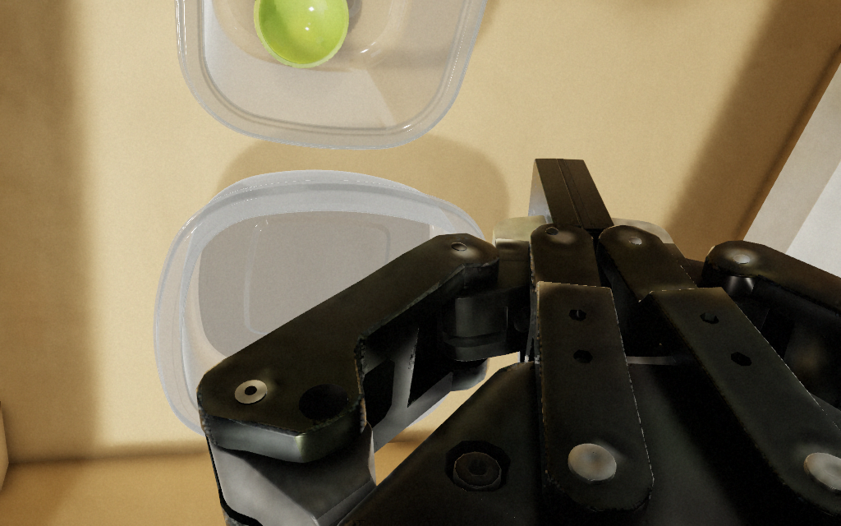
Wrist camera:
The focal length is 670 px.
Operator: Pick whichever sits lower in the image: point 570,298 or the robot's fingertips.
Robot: point 570,298
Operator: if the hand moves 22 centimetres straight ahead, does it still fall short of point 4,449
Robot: no
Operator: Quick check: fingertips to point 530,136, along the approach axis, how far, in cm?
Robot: 20.4 centimetres
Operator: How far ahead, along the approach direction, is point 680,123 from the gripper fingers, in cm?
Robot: 23.1 centimetres
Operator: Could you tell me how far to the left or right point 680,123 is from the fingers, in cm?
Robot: right 11.9 centimetres
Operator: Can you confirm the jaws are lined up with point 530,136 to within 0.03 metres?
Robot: no
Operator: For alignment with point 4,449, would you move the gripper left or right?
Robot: left
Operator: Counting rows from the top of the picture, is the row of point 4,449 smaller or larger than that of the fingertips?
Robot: larger
